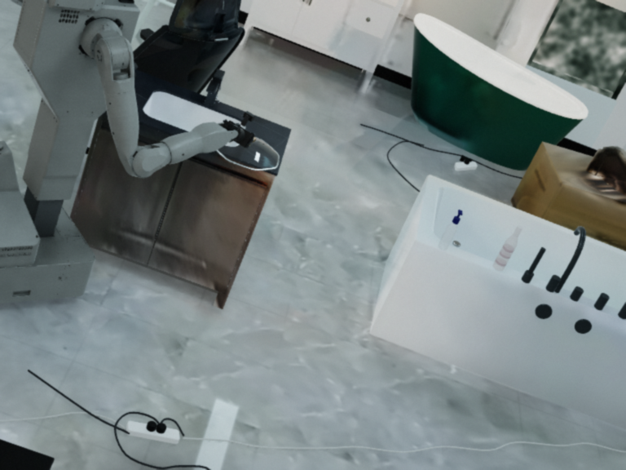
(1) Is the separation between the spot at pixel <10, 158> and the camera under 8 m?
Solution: yes
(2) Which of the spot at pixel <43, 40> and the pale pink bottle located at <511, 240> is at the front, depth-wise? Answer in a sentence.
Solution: The spot at pixel <43, 40> is closer.
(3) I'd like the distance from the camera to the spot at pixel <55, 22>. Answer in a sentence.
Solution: I'd estimate 3.79 m.
